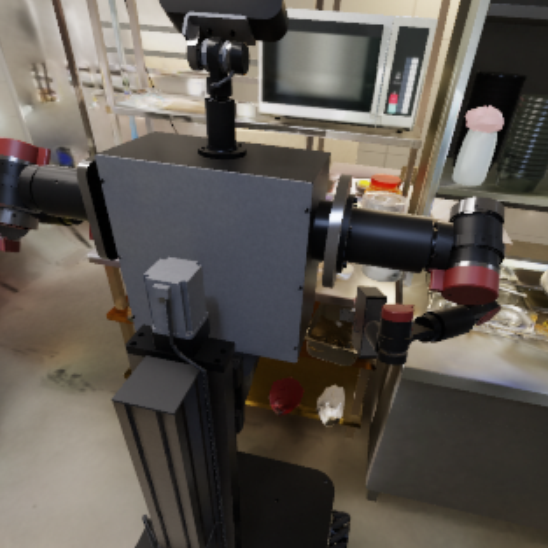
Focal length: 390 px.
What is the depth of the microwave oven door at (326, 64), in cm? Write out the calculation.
Actual size ≈ 39.7 cm
Edges: (259, 58), (384, 71)
Size in pixels = sqrt((384 - 259)^2 + (71 - 58)^2) = 126 px
Depth = focal length * actual size / size in pixels = 390 * 39.7 / 126 = 122.9 cm
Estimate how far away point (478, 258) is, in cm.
51.4
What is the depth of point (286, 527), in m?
1.209
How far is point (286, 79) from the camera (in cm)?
124.0
